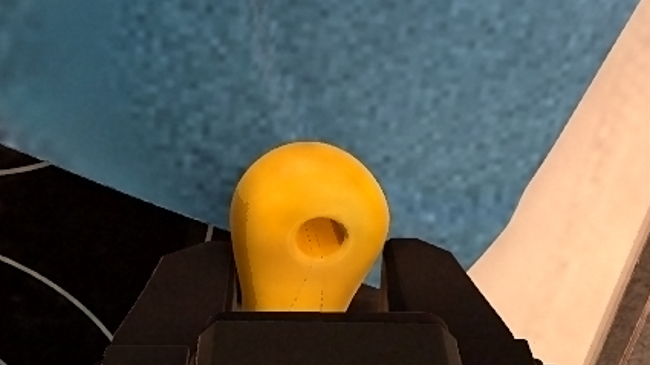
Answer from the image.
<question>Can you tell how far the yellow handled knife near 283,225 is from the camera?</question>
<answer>6.9 inches</answer>
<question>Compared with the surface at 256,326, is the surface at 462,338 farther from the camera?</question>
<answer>yes</answer>
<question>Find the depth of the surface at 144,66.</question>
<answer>8.1 inches</answer>
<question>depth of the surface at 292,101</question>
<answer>8.4 inches</answer>
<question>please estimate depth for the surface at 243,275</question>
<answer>7.2 inches</answer>
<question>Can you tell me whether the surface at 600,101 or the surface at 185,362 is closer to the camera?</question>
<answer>the surface at 185,362</answer>
